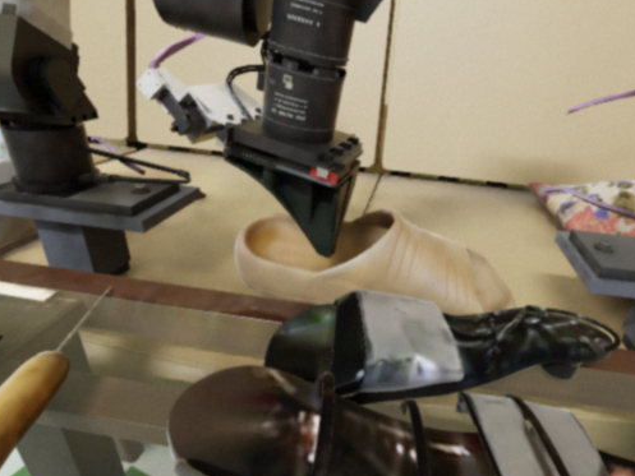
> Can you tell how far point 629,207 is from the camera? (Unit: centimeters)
51 centimeters
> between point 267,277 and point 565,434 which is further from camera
point 267,277
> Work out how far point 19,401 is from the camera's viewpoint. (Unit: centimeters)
19 centimeters
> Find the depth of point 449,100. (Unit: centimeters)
77 centimeters
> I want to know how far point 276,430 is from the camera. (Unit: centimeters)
14 centimeters
